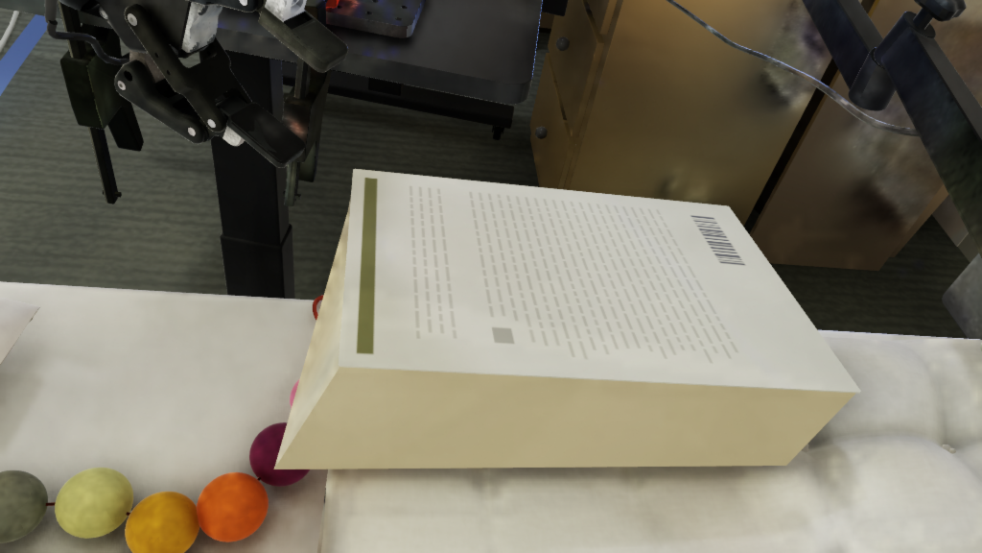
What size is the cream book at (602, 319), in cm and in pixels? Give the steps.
Physical size ≈ 21.4 cm
Endpoints: (317, 319), (809, 319)
Size in pixels = 809 - 317 = 492 px
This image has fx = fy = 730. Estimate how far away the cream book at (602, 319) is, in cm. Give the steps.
Depth = focal length * physical size / size in pixels = 730 * 21.4 / 492 = 31.8 cm
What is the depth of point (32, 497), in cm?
28.1
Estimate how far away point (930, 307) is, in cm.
167.2
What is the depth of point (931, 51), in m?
0.401
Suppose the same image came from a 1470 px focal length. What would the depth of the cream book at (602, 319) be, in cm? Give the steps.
Depth = focal length * physical size / size in pixels = 1470 * 21.4 / 492 = 63.9 cm
